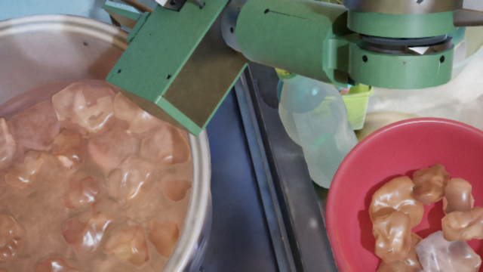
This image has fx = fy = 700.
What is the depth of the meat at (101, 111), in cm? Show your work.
Actual size ≈ 11.5 cm
Edges: (52, 103), (162, 121)
Apparent size = √((162 − 52)² + (121 − 103)²) = 111 px
Distance from the camera = focal length × actual size ÷ apparent size = 700 × 11.5 ÷ 111 = 72.5 cm
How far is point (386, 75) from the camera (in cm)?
33.0
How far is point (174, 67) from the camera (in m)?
0.43
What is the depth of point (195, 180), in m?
0.56
